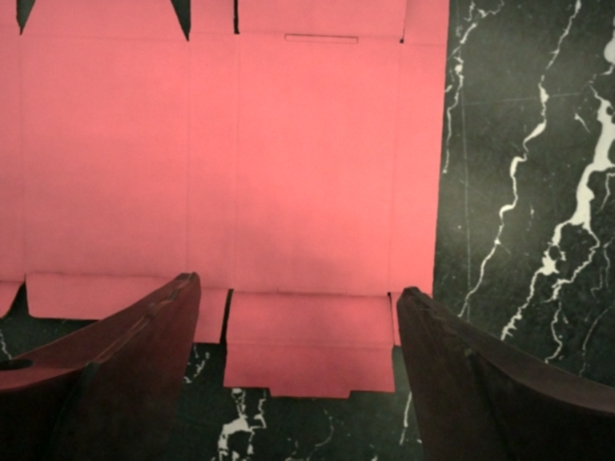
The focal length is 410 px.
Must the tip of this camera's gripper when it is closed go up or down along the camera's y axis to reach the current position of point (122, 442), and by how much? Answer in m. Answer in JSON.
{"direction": "down", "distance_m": 0.029}

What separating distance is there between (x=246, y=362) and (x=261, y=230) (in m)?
0.063

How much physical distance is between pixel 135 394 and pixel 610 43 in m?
0.251

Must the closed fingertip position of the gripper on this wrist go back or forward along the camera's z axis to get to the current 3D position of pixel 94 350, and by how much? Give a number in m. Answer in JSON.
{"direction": "back", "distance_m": 0.057}

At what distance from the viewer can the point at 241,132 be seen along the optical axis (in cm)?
20.1

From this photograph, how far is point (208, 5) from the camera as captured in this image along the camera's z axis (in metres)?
0.196

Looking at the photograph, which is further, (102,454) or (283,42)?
(283,42)

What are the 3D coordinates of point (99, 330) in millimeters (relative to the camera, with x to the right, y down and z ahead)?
(-47, 23, 93)

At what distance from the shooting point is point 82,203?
20.4 cm

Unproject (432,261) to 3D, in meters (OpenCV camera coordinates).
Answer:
(0.062, 0.015, 0.207)

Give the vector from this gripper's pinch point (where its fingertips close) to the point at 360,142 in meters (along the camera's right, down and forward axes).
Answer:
(0.029, -0.058, 0.062)

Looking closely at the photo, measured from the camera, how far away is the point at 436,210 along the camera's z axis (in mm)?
204

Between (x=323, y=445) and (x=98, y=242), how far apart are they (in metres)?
0.156

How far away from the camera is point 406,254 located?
20.7 cm

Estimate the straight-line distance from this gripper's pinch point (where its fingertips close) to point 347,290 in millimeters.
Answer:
73

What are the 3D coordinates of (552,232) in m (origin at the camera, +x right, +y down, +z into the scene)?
(0.124, 0.001, 0.209)

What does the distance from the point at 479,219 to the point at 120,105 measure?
0.186 m

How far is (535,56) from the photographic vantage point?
202 millimetres

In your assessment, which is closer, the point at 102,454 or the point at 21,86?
the point at 102,454

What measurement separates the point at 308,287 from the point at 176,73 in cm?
12.3

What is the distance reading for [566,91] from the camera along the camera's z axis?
0.203 metres

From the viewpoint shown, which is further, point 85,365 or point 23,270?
point 23,270

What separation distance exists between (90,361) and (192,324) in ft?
0.206

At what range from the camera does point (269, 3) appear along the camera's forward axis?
0.195m

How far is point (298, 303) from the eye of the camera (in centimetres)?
20.5
